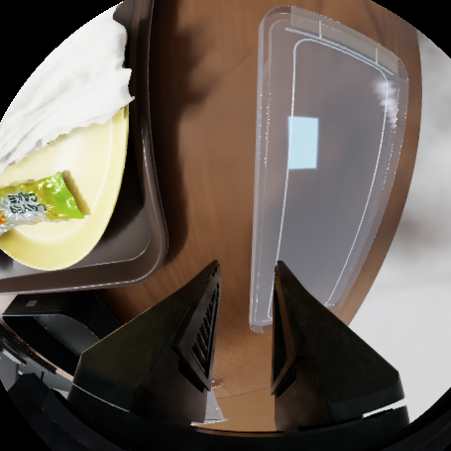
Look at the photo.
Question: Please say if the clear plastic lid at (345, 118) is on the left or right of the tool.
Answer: right

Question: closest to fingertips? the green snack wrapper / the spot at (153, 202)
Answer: the spot at (153, 202)

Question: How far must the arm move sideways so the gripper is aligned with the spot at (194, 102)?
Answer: 3.2 centimetres to the left

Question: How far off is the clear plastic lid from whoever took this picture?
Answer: 10.7 centimetres

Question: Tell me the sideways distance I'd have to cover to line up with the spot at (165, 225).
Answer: 5.2 centimetres to the left

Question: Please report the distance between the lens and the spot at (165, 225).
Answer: 11.3 centimetres

